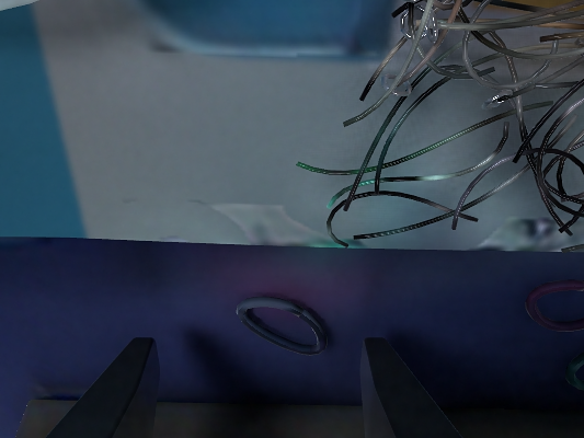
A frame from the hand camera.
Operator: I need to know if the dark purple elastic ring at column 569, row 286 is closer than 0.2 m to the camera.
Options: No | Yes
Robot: Yes
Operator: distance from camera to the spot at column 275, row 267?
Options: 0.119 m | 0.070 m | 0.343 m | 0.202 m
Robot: 0.119 m
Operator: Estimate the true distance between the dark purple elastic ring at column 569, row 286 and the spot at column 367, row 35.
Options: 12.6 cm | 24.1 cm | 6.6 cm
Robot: 6.6 cm
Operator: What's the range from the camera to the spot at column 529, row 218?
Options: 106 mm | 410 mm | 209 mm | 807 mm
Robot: 106 mm
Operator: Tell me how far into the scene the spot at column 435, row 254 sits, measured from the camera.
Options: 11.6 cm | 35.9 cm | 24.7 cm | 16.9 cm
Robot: 11.6 cm
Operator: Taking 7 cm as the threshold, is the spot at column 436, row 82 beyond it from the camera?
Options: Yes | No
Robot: Yes
